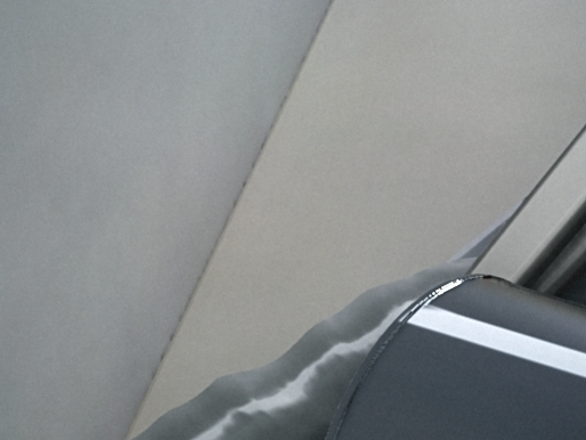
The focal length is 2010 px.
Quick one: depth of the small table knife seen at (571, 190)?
about 13.6 inches
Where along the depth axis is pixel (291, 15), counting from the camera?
about 22.5 inches
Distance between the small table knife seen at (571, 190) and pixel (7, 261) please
about 4.6 inches
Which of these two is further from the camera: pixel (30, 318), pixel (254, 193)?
pixel (254, 193)
